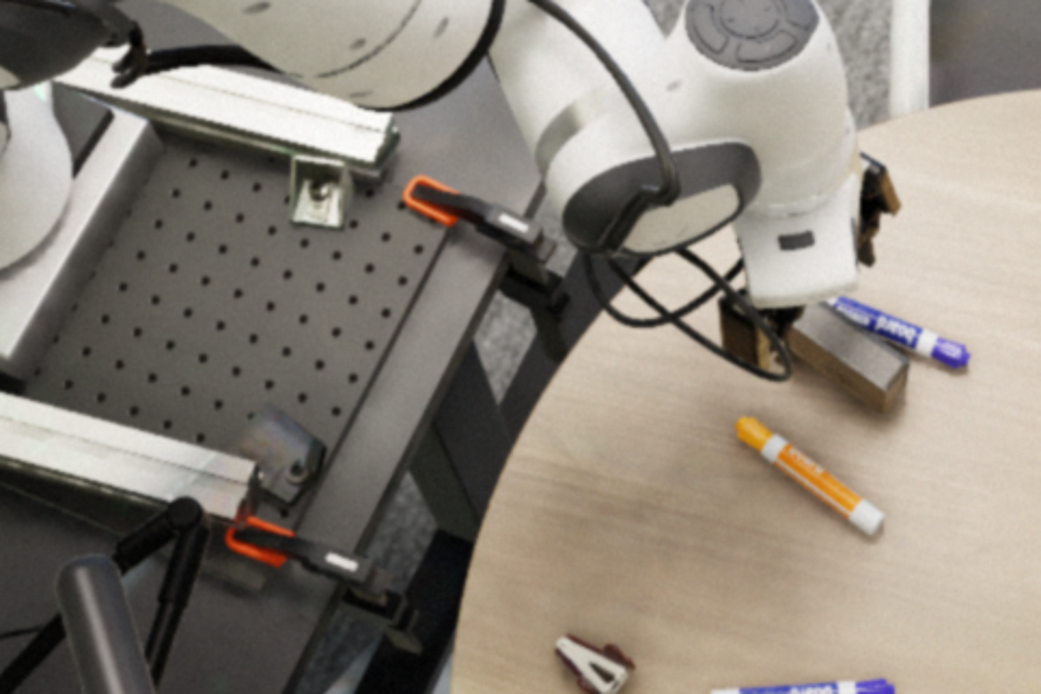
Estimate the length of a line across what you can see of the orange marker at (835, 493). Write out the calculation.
Physical span ≈ 9.6 cm
Opposite edges: (767, 442), (879, 526)
Span in the image = √((879 - 767)² + (526 - 442)²) = 140 px
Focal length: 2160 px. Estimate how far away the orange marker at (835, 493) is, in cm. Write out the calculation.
Depth = focal length × physical span / span in the image = 2160 × 9.6 / 140 = 148.1 cm
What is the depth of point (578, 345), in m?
1.537
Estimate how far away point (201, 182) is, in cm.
154.2
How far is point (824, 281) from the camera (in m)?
1.244
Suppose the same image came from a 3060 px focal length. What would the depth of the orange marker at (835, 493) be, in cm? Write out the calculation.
Depth = focal length × physical span / span in the image = 3060 × 9.6 / 140 = 209.8 cm
